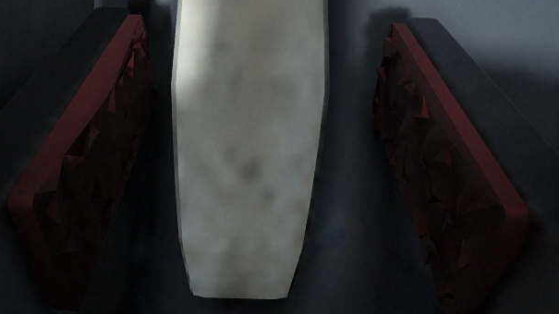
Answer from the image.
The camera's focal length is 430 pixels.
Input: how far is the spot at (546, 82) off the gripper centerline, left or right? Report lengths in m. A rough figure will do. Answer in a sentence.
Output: Compared with the fingertips, the spot at (546, 82) sits off to the side by 0.05 m to the right.
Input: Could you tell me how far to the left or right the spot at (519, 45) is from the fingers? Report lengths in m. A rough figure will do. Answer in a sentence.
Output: The lateral shift required before the jaws line up with the spot at (519, 45) is 0.05 m to the right.
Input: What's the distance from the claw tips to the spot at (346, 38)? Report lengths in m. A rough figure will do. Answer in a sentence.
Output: The gap from the gripper tips to the spot at (346, 38) is around 0.02 m.
